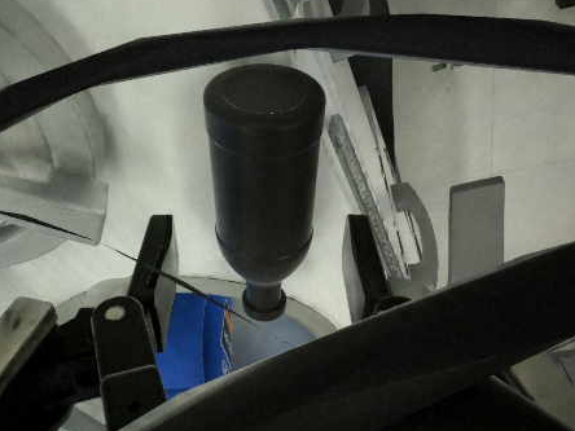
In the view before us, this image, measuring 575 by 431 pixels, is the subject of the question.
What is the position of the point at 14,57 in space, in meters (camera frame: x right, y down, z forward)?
(-0.073, -0.042, 0.142)

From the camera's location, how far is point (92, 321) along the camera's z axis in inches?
4.93

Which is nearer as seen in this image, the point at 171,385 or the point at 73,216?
the point at 73,216

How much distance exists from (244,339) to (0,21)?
26.6 cm

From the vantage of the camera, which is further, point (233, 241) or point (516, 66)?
point (233, 241)

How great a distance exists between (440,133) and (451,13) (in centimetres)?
30.9

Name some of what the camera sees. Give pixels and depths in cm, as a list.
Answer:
- black bottle (286, 110): 14.4 cm

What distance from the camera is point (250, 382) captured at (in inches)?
0.99

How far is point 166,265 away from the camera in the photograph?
0.492 ft

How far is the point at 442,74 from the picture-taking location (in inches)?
46.93

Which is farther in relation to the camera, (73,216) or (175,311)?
(175,311)

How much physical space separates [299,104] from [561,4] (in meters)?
1.04

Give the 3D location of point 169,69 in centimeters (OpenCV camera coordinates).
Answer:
(-1.6, -1.9, 7.1)

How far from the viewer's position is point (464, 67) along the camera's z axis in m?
1.18

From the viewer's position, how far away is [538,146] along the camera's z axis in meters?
1.36

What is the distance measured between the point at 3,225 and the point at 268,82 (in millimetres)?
123

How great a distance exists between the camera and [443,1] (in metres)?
1.07

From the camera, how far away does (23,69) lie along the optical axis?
0.14 meters
